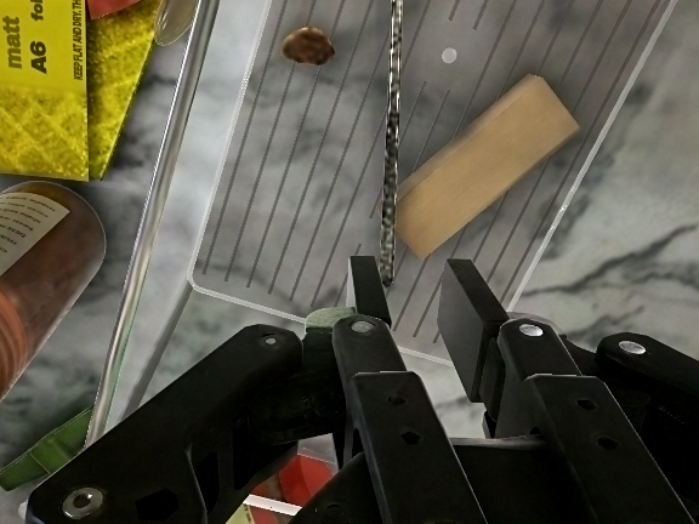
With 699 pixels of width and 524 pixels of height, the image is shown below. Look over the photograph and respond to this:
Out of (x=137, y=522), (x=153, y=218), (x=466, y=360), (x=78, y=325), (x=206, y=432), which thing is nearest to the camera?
(x=137, y=522)

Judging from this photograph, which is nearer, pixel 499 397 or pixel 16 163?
pixel 499 397

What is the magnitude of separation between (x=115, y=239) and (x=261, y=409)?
0.523ft

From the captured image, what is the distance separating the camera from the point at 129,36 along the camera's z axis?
0.218 m

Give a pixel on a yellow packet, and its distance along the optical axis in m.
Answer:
(108, 64), 0.221 m

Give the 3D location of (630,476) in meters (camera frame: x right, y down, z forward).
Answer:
(0.037, 0.029, 0.085)

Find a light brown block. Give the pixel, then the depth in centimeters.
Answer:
[466,161], 23.1 centimeters

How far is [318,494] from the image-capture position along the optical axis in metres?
0.087

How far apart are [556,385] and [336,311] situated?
0.176 ft

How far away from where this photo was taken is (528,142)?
230 mm

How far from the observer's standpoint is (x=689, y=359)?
0.122 metres

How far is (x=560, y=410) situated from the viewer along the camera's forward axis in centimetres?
9.7

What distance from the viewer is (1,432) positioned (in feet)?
0.931

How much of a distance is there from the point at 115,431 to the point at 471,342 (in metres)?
0.083

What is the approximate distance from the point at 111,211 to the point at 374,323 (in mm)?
161

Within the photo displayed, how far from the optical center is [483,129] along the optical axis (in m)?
0.227

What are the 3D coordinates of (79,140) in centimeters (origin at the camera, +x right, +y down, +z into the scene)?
(-10.4, -4.7, 22.9)

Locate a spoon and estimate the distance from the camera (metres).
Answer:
(396, 36), 0.214 metres

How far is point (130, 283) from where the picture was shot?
0.121 m
